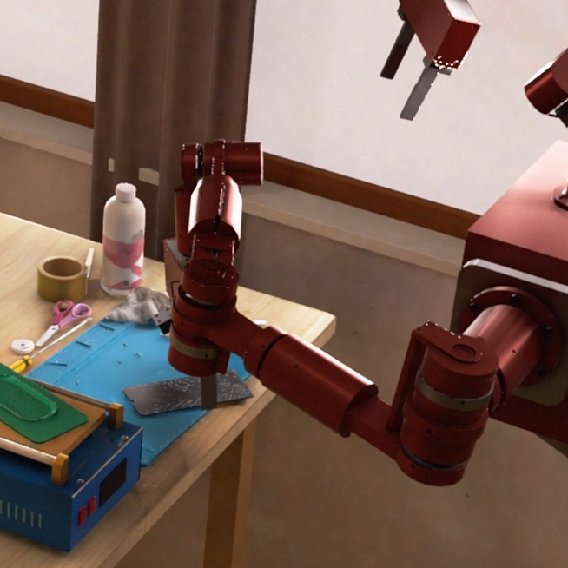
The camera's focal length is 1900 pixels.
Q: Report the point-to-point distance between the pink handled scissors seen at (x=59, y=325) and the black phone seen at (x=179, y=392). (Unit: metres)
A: 0.23 m
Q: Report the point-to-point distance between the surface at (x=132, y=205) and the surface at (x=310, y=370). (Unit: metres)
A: 0.73 m
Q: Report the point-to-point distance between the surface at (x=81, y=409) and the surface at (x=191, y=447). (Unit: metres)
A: 0.21 m
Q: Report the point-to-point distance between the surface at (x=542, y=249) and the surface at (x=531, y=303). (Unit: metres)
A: 0.07 m
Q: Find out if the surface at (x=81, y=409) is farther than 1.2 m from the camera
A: yep
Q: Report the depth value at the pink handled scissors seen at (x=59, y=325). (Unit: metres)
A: 2.63 m
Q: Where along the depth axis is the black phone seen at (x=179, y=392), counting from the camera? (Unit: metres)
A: 2.50 m
